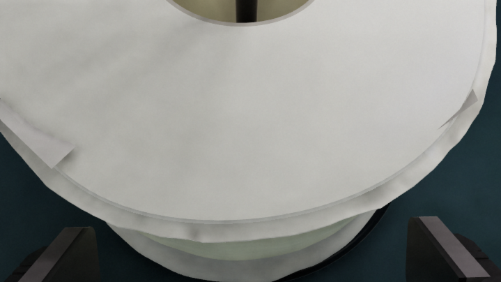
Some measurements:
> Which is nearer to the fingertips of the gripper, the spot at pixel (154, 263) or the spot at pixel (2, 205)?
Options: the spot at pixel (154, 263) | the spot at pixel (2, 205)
the spot at pixel (154, 263)
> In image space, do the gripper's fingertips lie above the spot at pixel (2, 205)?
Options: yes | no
no
